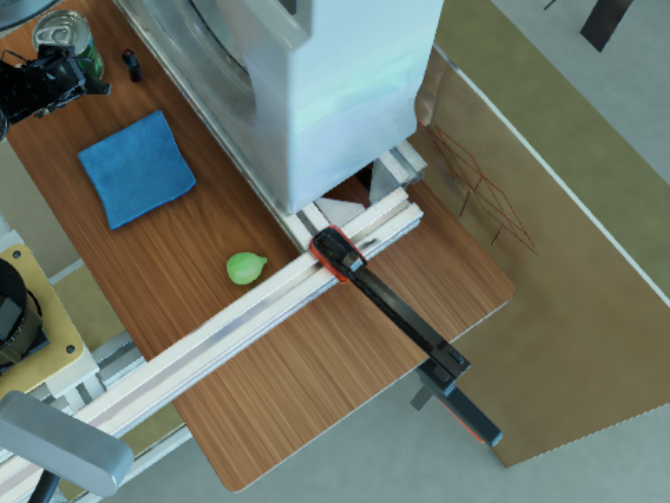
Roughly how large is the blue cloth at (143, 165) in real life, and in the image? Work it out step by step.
Physical size ≈ 10.6 cm
Edge pixels: (95, 190), (178, 148)
Apparent size = √((178 − 95)² + (190 − 148)²) = 93 px
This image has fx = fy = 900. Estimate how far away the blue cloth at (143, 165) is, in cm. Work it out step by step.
Distance from the camera = focal length × physical size ÷ apparent size = 900 × 10.6 ÷ 93 = 102.6 cm
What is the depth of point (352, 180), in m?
1.009
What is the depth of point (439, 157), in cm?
103.5
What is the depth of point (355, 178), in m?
1.010
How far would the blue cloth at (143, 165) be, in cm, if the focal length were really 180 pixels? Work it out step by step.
Distance from the camera = focal length × physical size ÷ apparent size = 180 × 10.6 ÷ 93 = 20.5 cm
